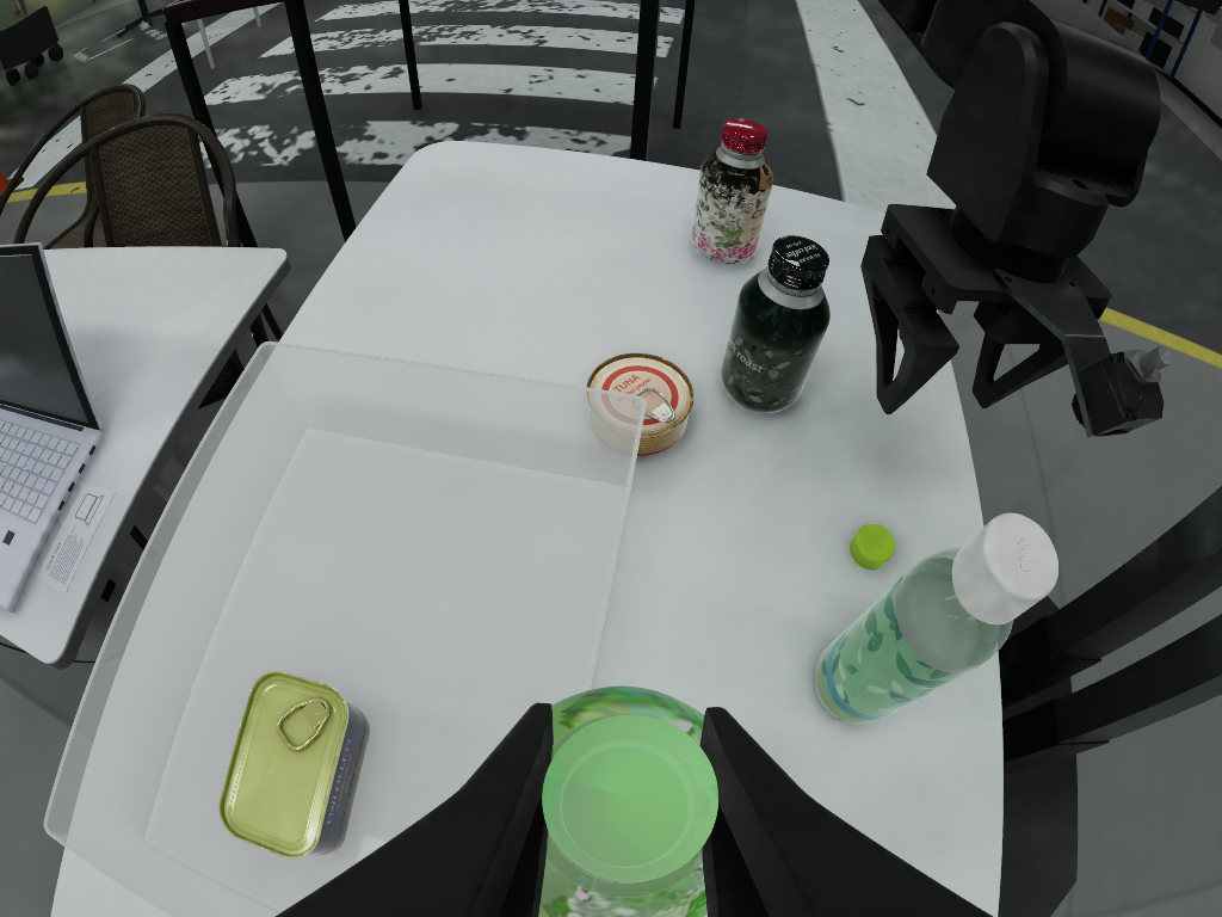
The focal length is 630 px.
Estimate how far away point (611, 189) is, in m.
0.640
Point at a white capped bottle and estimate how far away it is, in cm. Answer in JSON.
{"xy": [880, 658], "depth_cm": 27.2}
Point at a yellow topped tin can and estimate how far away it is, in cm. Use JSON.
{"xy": [310, 792], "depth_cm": 26.7}
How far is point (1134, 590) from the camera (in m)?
0.426
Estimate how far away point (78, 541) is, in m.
0.493
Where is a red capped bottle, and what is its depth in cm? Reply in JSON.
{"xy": [720, 202], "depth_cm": 51.3}
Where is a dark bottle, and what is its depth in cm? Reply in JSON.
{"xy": [765, 320], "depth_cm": 39.8}
